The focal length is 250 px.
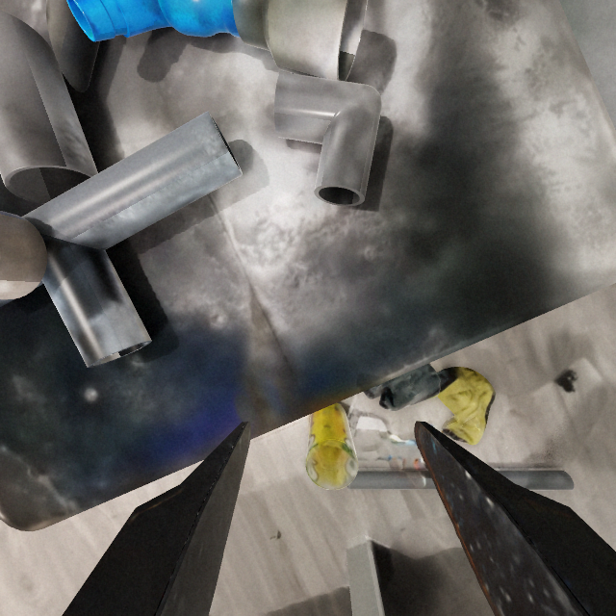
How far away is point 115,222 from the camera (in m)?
0.134

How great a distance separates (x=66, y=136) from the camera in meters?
0.133

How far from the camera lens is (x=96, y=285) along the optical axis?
0.135m

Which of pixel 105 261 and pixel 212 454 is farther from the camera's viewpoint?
pixel 105 261

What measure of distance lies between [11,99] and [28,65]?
23 millimetres

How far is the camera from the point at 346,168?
0.408ft

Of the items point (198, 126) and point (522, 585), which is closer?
point (522, 585)

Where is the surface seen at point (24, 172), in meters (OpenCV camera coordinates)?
(-0.160, -0.076, 0.143)

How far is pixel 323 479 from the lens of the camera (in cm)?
33.0

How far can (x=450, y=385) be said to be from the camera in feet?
1.351

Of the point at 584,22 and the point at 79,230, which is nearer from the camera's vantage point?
the point at 79,230

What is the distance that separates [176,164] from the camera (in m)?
0.125

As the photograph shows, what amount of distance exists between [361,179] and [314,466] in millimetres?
351

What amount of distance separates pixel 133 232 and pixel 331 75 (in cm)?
13.6

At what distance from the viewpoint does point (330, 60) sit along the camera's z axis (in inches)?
4.76

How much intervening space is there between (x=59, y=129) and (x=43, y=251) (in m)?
0.064

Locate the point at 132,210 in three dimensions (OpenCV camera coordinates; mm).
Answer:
(-92, -51, 132)
